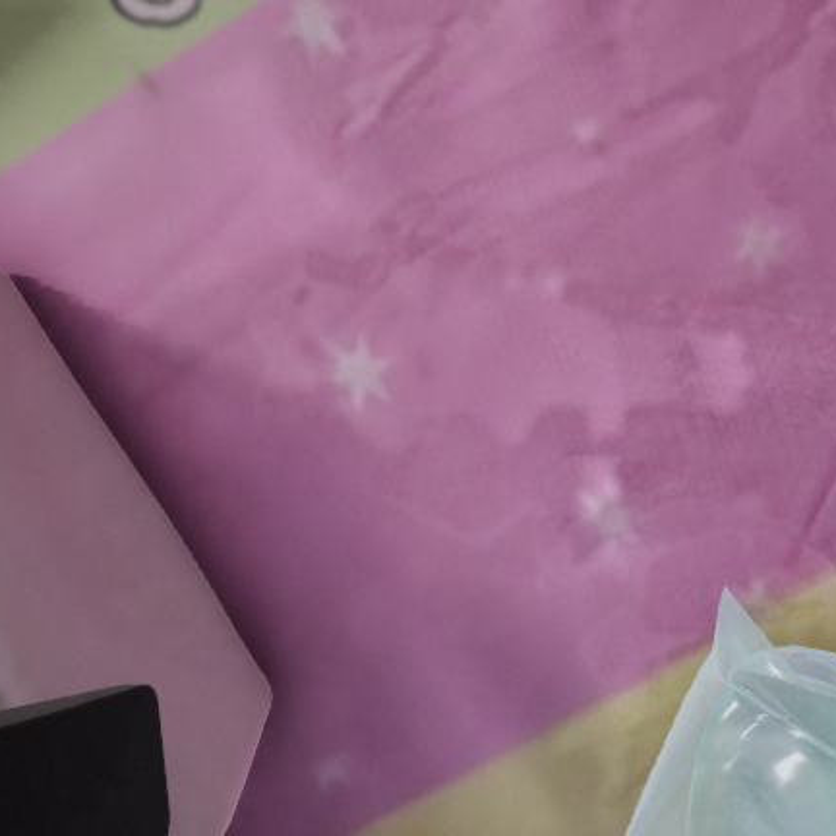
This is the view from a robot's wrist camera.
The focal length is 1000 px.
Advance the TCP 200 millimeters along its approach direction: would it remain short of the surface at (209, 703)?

no

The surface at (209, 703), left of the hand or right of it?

left

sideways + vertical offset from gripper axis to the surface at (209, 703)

57 millimeters to the left, then 32 millimeters down

